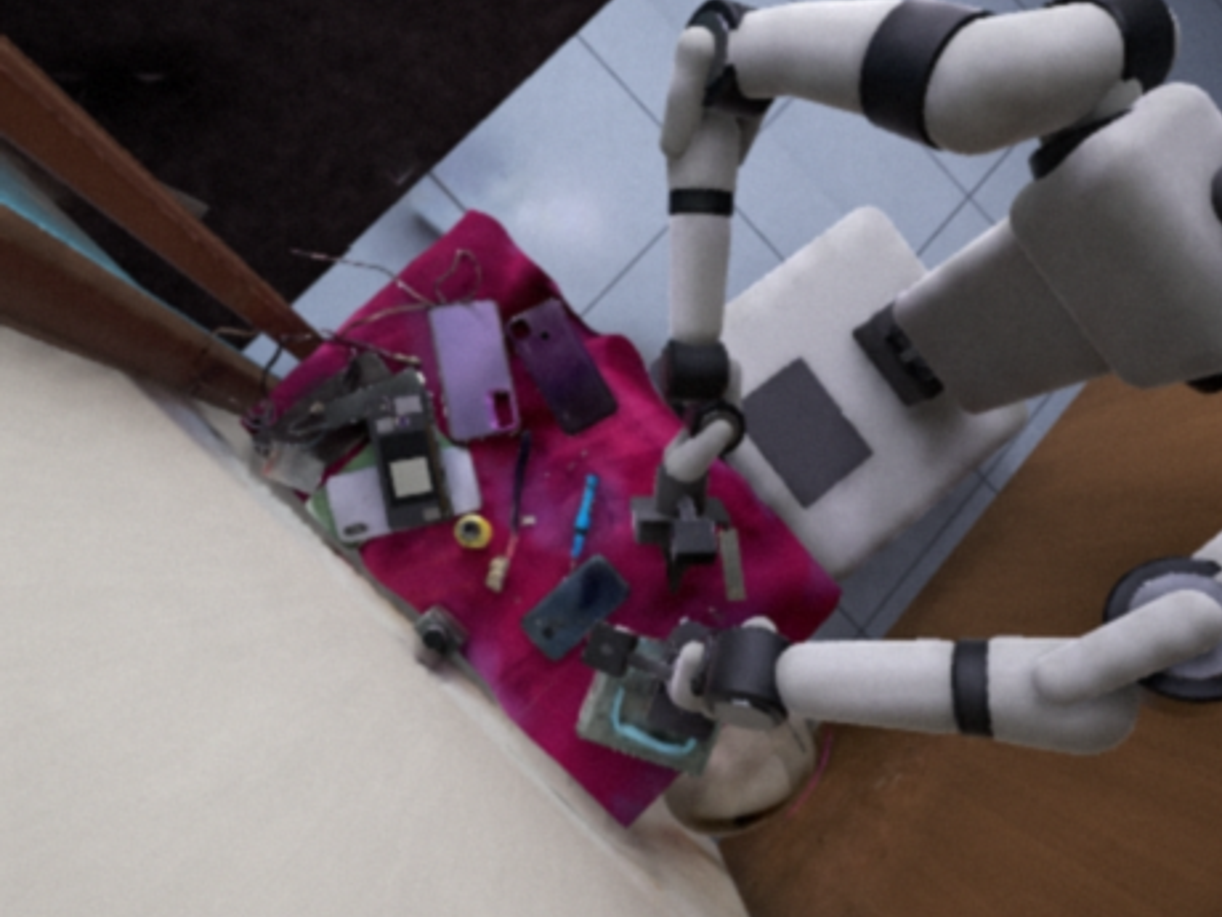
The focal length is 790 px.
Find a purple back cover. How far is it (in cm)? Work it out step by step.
Location: (569, 370)
Edges: (529, 311), (594, 425)
Apparent span = √((594 - 529)² + (425 - 311)²) = 131 px
Actual span ≈ 15.6 cm
Depth = focal length × actual span / apparent span = 790 × 15.6 / 131 = 94.1 cm
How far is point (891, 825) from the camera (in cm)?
98.4
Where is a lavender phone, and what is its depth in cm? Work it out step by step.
Location: (466, 407)
Edges: (463, 303), (485, 438)
Apparent span = √((485 - 463)² + (438 - 303)²) = 137 px
Actual span ≈ 16.2 cm
Depth = focal length × actual span / apparent span = 790 × 16.2 / 137 = 93.4 cm
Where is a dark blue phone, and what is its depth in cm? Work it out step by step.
Location: (580, 610)
Edges: (535, 642), (616, 571)
Apparent span = √((616 - 535)² + (642 - 571)²) = 108 px
Actual span ≈ 12.3 cm
Depth = focal length × actual span / apparent span = 790 × 12.3 / 108 = 90.0 cm
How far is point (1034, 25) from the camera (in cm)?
51.4
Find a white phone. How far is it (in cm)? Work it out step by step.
Location: (354, 490)
Edges: (349, 473), (366, 539)
Apparent span = √((366 - 349)² + (539 - 473)²) = 68 px
Actual span ≈ 7.6 cm
Depth = focal length × actual span / apparent span = 790 × 7.6 / 68 = 88.3 cm
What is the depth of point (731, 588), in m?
0.965
